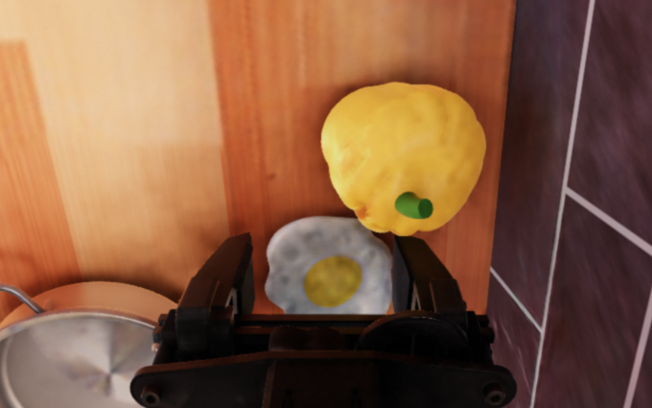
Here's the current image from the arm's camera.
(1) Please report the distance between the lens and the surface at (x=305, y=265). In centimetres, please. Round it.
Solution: 23
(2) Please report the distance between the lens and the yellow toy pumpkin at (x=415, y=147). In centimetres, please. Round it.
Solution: 18
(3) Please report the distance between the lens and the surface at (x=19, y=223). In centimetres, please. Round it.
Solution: 21
